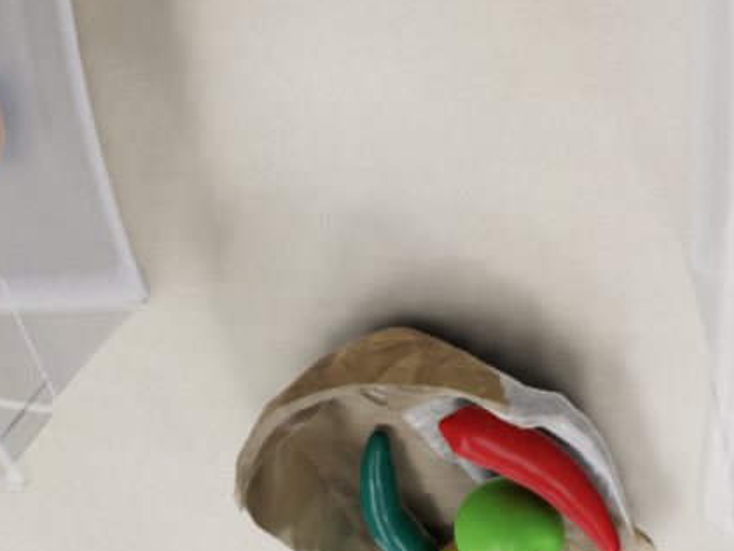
1. How far would I have to move to get from the red toy chili pepper near [549, 464] to the green toy apple near [498, 529] in a straight line?
3.2 cm.
2. Distance of the green toy apple near [498, 529] from the lens?
21.4 cm.
3. Estimate how far from the lens the surface at [649, 196] is.
17.9 cm.
4. Estimate how far from the lens the red toy chili pepper near [549, 464] is.
21.2 cm.
5. Where along the depth axis is the surface at [568, 130], counting from the camera?
17.8 cm.
6. The surface at [556, 499] and the surface at [247, 86]: distance?
18.5 cm.
7. If I'm looking through this camera, how far away is the surface at [383, 137]?
19.8 cm.
